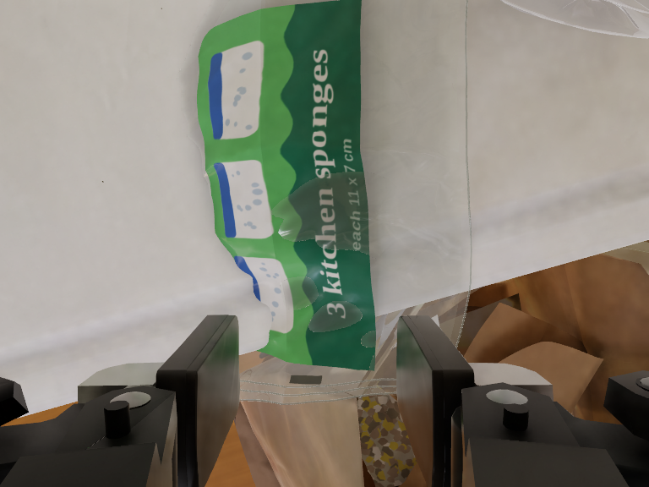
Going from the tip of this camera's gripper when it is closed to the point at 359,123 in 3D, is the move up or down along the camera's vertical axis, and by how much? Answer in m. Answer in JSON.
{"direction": "up", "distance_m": 0.063}

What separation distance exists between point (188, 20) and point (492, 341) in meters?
0.340

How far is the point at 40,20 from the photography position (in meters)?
0.156

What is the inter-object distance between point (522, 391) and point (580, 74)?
0.129m

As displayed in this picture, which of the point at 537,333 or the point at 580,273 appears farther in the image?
the point at 537,333

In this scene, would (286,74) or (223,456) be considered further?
(223,456)

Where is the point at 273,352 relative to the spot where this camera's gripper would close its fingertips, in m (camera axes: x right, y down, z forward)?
(-0.016, 0.012, 0.053)

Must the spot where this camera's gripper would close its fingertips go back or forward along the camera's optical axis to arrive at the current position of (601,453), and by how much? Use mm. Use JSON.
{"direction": "back", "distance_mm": 70}

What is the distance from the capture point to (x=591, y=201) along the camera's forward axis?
0.163 m

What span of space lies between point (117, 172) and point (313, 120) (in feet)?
0.225

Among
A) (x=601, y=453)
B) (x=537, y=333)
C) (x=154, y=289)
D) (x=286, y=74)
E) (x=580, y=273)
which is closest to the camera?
(x=601, y=453)

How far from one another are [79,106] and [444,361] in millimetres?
143

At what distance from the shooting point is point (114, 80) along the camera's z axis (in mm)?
158

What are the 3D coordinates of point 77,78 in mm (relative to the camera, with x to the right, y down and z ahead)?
(-81, -54, 158)

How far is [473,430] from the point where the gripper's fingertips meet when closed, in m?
0.060

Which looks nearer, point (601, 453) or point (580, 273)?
point (601, 453)

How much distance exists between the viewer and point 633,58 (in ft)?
0.513

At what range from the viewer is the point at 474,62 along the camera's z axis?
0.157 meters

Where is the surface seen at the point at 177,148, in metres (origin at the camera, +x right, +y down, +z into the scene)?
(-0.049, -0.032, 0.160)

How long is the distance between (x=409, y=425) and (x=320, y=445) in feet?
0.914

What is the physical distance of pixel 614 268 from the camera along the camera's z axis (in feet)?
1.074

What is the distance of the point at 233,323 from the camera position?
0.105 metres

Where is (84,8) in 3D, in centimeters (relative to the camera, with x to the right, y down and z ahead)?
(-7.7, -7.6, 15.6)

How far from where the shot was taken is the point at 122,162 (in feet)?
0.528

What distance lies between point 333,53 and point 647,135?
0.107 meters

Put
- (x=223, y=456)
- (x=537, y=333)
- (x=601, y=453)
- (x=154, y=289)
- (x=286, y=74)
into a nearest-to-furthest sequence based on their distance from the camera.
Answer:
(x=601, y=453) → (x=286, y=74) → (x=154, y=289) → (x=537, y=333) → (x=223, y=456)

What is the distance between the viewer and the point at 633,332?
0.343 meters
